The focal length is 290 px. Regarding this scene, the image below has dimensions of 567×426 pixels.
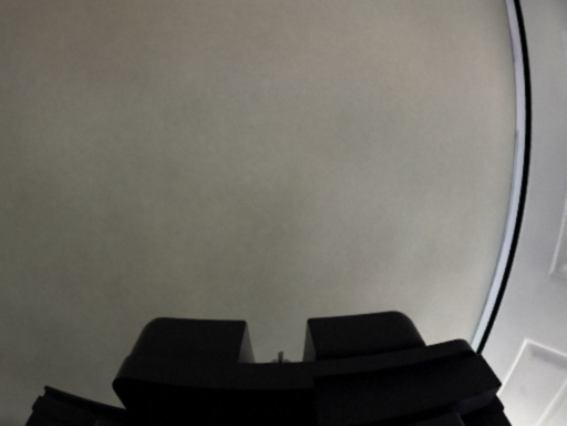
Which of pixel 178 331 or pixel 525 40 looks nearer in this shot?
pixel 178 331

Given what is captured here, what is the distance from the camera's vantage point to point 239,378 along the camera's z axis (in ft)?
0.114

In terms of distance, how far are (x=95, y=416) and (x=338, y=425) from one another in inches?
1.47

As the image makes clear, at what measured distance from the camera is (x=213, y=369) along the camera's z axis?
36 millimetres

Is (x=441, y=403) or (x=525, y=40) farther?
(x=525, y=40)

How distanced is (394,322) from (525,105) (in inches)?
30.09

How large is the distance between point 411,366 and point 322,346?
0.048ft

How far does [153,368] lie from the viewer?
0.035 meters

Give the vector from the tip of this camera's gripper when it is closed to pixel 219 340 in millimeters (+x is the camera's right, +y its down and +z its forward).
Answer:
(-9, -64, -101)

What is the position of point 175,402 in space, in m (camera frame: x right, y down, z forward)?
(-0.016, 0.028, 0.034)

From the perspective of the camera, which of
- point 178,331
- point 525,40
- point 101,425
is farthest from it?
point 525,40

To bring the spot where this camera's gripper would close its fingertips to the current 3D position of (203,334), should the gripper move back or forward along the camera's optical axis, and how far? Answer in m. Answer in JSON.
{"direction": "back", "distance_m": 0.100}

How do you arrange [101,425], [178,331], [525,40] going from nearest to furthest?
[101,425] → [178,331] → [525,40]

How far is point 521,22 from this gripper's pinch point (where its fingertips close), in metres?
0.873

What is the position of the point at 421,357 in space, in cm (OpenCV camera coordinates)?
(2.1, 2.2, 3.6)

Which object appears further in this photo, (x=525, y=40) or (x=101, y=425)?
(x=525, y=40)

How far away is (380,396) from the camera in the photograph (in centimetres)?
3.2

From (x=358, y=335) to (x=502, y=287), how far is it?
782mm

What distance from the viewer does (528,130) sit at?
48.5 cm

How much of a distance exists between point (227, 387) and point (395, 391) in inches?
0.92

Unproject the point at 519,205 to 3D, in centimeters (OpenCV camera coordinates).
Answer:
(57.5, -1.7, 52.7)

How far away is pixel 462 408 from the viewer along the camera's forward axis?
30mm

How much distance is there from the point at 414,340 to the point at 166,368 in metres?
0.040

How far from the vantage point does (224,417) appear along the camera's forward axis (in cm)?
3.9

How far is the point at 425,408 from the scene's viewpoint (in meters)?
0.029

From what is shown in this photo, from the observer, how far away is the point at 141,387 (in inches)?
1.31

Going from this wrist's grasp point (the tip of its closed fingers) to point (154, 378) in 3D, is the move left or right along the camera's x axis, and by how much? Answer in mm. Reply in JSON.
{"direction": "left", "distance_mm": 16}
